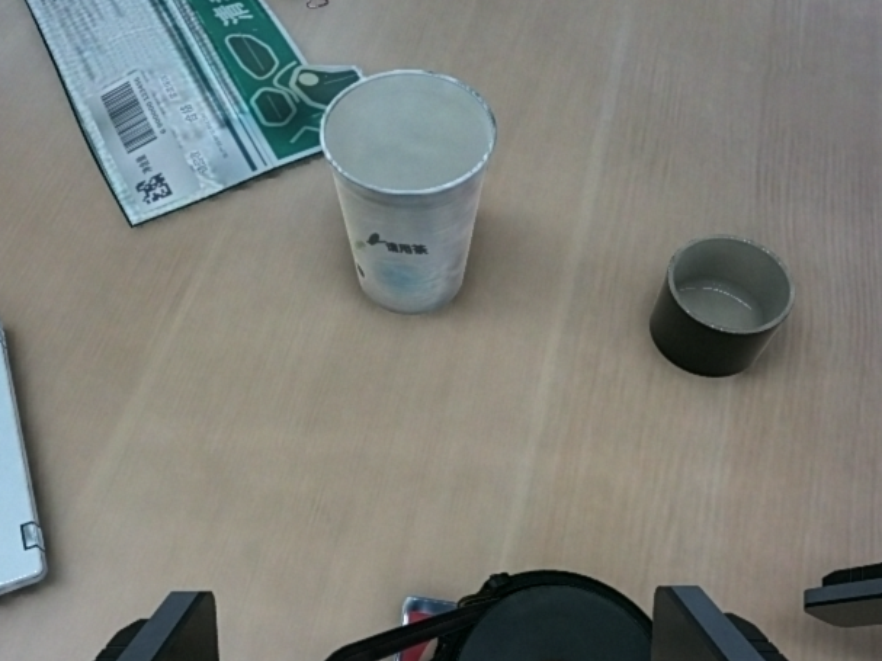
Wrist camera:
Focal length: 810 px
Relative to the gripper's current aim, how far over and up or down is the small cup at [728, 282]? right: 15 cm; up: 6 cm
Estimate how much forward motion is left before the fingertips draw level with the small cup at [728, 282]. 26 cm
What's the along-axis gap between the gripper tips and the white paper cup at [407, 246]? 22 cm
